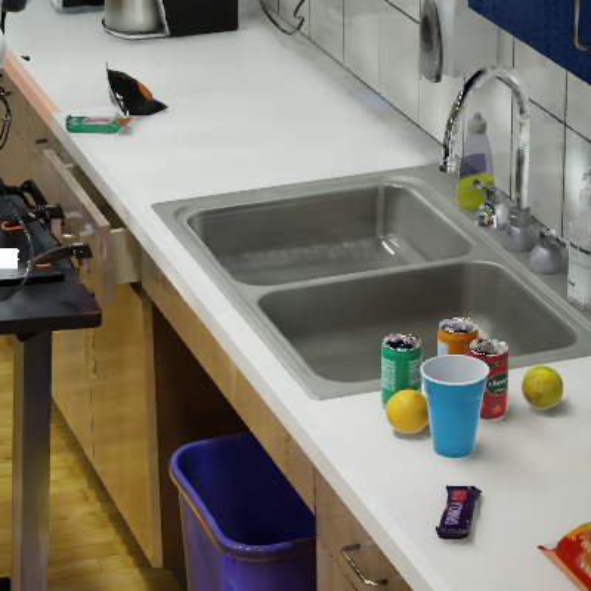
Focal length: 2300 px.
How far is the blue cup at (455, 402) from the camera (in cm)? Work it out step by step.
True size ≈ 14.0 cm
Endpoints: (455, 354), (455, 457)
Apparent size = 457 - 354 = 103 px
Distance = focal length · true size / apparent size = 2300 · 14.0 / 103 = 312.6 cm
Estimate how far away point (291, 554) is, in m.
3.625
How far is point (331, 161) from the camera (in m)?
4.185
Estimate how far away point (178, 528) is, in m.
4.337
